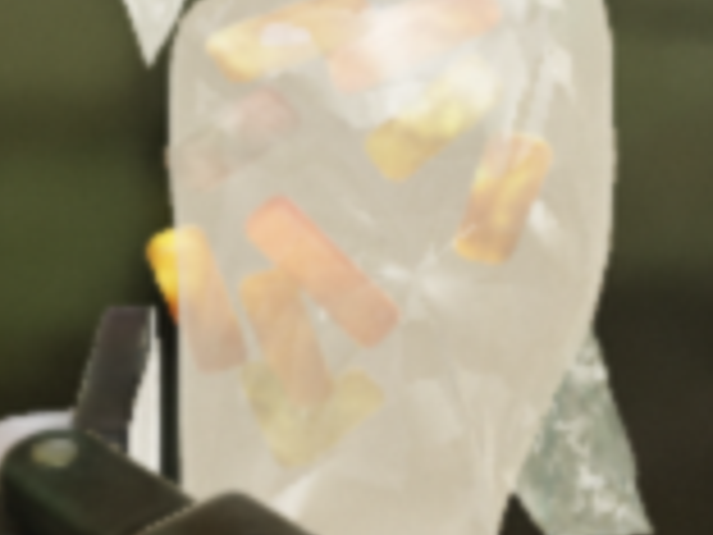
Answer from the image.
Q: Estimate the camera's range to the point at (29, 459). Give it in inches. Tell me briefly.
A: Roughly 4.3 inches.
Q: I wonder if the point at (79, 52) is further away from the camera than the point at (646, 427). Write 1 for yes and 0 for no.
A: 0
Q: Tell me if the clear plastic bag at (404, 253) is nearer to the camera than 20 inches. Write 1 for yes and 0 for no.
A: 1
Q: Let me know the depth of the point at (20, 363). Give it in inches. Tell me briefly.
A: Depth: 9.0 inches.
